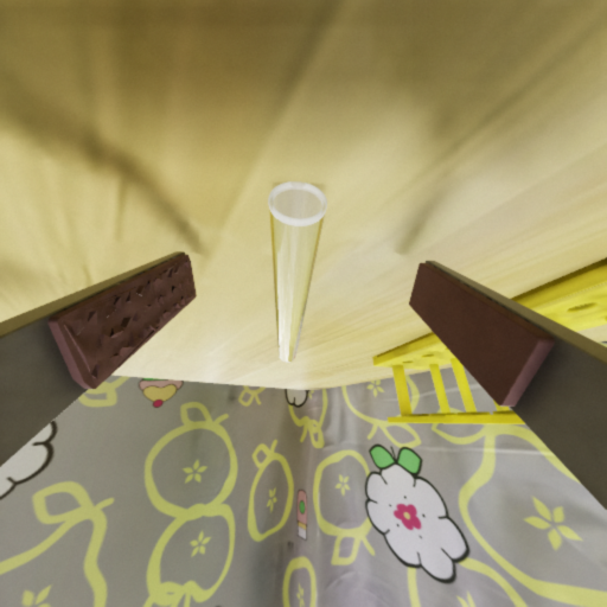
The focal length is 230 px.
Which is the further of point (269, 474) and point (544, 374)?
point (269, 474)

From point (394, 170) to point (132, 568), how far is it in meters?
0.552

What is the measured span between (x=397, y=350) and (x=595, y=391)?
9.10 inches

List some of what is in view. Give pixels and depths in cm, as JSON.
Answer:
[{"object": "yellow test tube rack", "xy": [407, 356], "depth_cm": 25.0}, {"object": "clear test tube", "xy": [292, 209], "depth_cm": 8.9}]

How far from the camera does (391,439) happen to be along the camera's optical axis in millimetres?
439

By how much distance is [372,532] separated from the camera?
44.4 cm

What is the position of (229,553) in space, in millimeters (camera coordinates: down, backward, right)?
(420, -379, -125)

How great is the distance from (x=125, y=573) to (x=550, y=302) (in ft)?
1.879

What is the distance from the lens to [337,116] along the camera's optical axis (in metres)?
0.063

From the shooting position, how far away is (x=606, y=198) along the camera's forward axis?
0.087 meters

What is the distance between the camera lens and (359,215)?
0.307 feet

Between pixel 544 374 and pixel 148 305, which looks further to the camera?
pixel 148 305

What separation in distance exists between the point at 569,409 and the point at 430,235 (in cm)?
8.2

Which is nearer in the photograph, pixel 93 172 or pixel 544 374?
pixel 544 374

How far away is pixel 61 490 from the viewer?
319mm

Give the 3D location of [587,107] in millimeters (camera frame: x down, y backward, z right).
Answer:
(-54, -62, 78)

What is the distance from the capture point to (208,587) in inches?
13.63

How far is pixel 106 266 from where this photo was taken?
12.3cm
